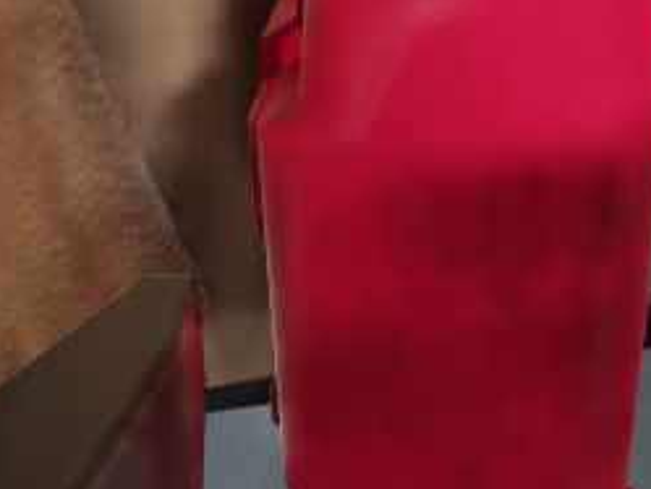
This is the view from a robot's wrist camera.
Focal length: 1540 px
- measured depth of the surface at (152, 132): 15.2 cm
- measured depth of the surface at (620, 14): 10.9 cm
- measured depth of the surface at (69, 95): 14.0 cm
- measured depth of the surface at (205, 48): 14.5 cm
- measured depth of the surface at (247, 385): 17.4 cm
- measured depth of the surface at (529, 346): 12.5 cm
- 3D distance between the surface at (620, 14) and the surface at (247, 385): 7.9 cm
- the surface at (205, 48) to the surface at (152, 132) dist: 1.2 cm
